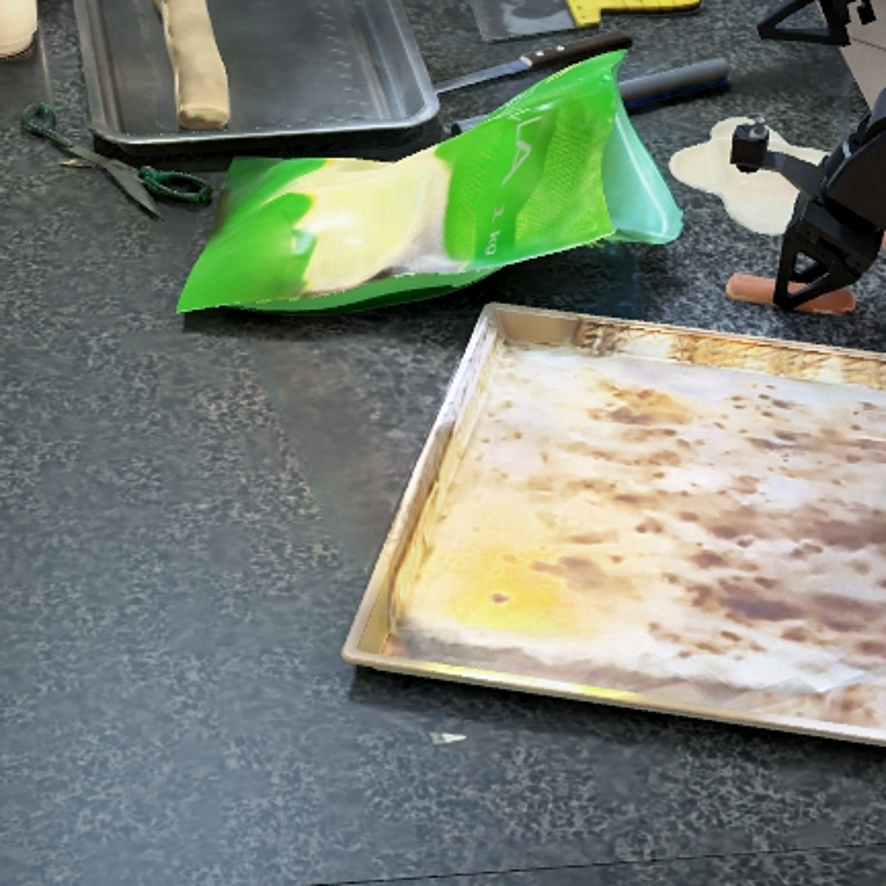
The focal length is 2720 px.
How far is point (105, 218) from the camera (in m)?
2.20
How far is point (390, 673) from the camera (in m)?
1.74
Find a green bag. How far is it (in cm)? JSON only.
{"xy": [339, 243], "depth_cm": 207.3}
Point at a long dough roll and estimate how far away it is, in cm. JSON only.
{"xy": [193, 50], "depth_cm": 239.7}
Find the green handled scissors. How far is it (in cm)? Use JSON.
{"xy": [122, 177], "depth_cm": 224.4}
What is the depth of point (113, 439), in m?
1.94
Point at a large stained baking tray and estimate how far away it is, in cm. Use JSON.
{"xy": [694, 519], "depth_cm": 189.2}
